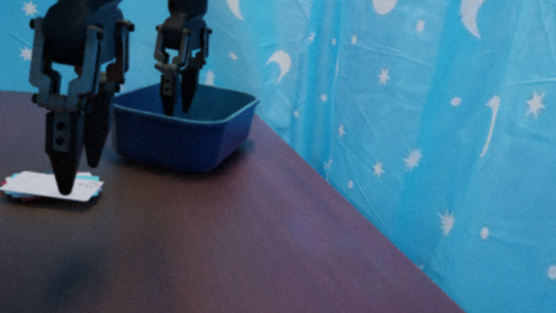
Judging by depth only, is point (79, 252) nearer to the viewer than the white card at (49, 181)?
Yes

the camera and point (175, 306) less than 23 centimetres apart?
No

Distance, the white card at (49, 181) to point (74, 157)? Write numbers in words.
Twenty-two centimetres

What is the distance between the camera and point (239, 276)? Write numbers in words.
Forty-five centimetres

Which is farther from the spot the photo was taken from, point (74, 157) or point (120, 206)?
Point (120, 206)

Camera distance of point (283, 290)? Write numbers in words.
Forty-four centimetres

